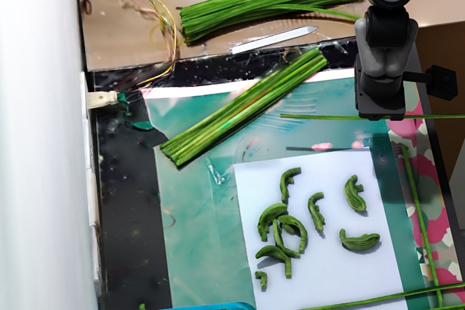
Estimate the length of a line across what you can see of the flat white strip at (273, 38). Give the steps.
True size: about 14.6 cm
Endpoints: (232, 50), (317, 27)
Size in the image = sqrt((317 - 232)^2 + (50 - 27)^2) = 88 px
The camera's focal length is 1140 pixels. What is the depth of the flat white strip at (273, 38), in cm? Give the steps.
Distance from the camera = focal length * true size / size in the image = 1140 * 14.6 / 88 = 189.1 cm
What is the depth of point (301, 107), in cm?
179.0
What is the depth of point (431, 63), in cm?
199.5
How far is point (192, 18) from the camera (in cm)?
182.0
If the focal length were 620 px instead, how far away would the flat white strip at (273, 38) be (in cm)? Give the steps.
Distance from the camera = focal length * true size / size in the image = 620 * 14.6 / 88 = 102.9 cm
